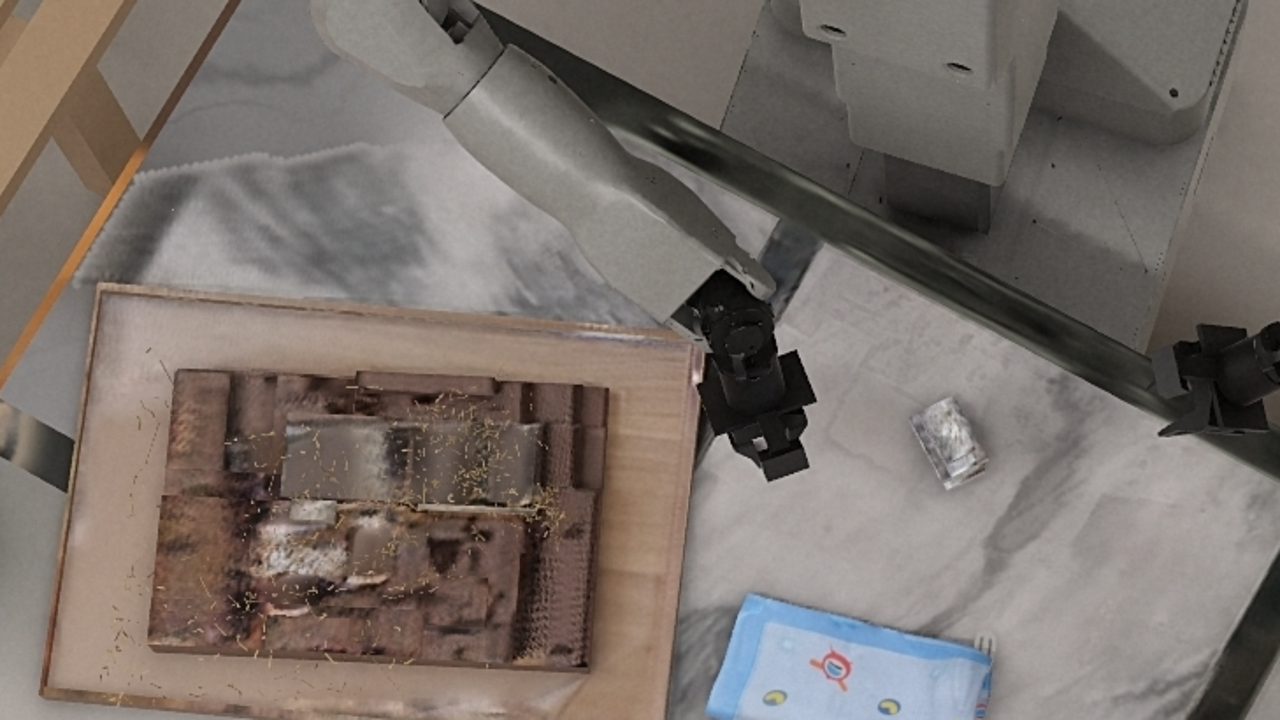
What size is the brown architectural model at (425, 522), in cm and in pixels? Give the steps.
Real span: about 43.7 cm
Endpoints: (159, 515), (600, 527)
Span in pixels = sqrt((600 - 159)^2 + (527 - 515)^2) = 441 px
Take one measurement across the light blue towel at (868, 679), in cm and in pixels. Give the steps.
Real span: about 25.9 cm
Endpoints: (730, 640), (984, 712)
Span in pixels = sqrt((984 - 730)^2 + (712 - 640)^2) = 264 px
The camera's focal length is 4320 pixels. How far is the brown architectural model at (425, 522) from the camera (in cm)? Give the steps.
Depth = focal length * real span / span in pixels = 4320 * 43.7 / 441 = 428.1 cm
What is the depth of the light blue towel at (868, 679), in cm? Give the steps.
Depth = focal length * real span / span in pixels = 4320 * 25.9 / 264 = 423.8 cm
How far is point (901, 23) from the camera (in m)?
3.82
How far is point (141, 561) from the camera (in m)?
4.30
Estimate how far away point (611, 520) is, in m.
4.29
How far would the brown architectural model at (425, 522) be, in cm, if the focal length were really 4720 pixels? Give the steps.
Depth = focal length * real span / span in pixels = 4720 * 43.7 / 441 = 467.7 cm
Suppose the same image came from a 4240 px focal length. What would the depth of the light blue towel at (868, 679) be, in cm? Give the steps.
Depth = focal length * real span / span in pixels = 4240 * 25.9 / 264 = 416.0 cm
